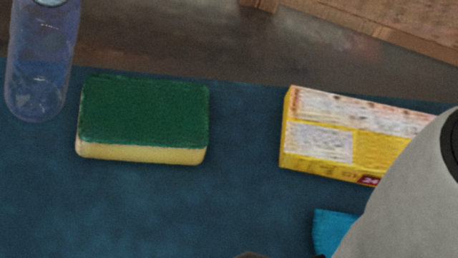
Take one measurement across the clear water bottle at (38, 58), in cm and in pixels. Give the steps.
Actual span ≈ 5.1 cm
Edge pixels: (7, 56), (72, 62)
Span in pixels = √((72 − 7)² + (62 − 56)²) = 65 px
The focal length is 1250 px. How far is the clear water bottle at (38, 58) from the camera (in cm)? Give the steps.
Distance = focal length × actual span / span in pixels = 1250 × 5.1 / 65 = 98.1 cm
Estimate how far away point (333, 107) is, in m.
1.098
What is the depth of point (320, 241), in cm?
103.2
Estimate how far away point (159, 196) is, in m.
1.042
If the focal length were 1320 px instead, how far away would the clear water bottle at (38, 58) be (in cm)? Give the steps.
Distance = focal length × actual span / span in pixels = 1320 × 5.1 / 65 = 103.6 cm
